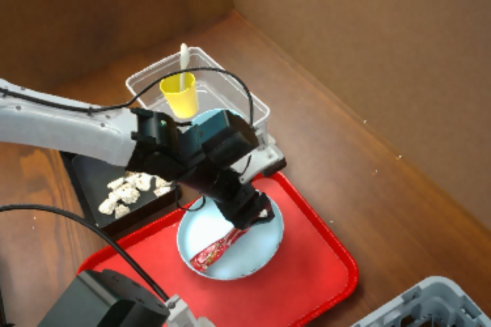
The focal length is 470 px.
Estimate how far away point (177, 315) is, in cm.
37.9
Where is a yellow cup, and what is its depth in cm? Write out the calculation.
Pixel: (183, 106)
Endpoints: (166, 98), (196, 93)
Span in pixels = √((196 - 166)² + (98 - 93)²) = 30 px
True span ≈ 6.5 cm
Distance from the camera = focal length × true span / span in pixels = 470 × 6.5 / 30 = 101.8 cm
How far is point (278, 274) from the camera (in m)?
0.757
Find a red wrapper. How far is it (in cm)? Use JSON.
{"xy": [200, 259], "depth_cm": 78.0}
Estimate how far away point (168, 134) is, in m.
0.609
